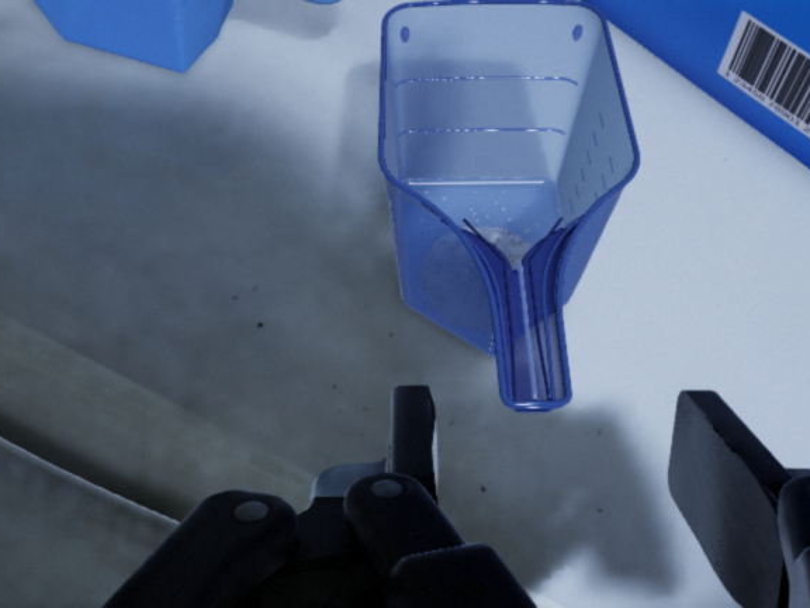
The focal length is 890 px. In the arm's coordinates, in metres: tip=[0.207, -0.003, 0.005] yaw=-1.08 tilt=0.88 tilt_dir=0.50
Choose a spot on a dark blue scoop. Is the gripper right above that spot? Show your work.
Dark blue scoop: pixel (452, 97)
Going straight down, the gripper lands at: (500, 552)
Gap right in the picture ≈ -0.012 m
Gap up in the picture ≈ 0.131 m
Picture right, in the arm's axes = (cos(yaw), sin(yaw)) = (cos(-1.08), sin(-1.08)) = (0.471, -0.882)
Picture up, in the arm's axes = (-sin(yaw), cos(yaw)) = (0.882, 0.471)
Move = gap right × picture right + gap up × picture up = -0.012 × (0.471, -0.882) + 0.131 × (0.882, 0.471) = (0.110, 0.072) m
Goal = tip + move = (0.207, -0.003) + (0.110, 0.072) = (0.317, 0.069) m
Length of the move = √(0.110² + 0.072²) = 0.131 m
Lined up (within 0.02 m)? 0.131 ≥ 0.02, so no
